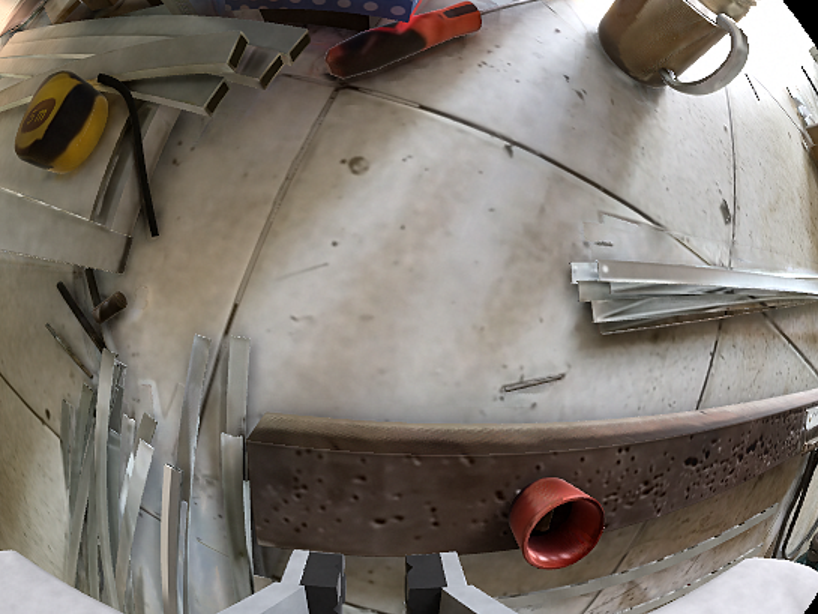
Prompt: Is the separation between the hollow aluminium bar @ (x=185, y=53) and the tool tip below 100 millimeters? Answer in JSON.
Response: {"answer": false}

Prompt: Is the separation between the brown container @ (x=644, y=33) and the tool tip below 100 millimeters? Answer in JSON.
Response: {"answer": false}

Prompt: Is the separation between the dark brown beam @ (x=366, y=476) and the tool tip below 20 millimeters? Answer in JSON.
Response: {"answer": false}

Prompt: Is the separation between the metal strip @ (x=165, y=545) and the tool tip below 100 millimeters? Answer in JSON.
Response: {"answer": false}

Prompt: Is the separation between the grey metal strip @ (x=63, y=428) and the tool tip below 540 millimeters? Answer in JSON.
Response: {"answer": true}

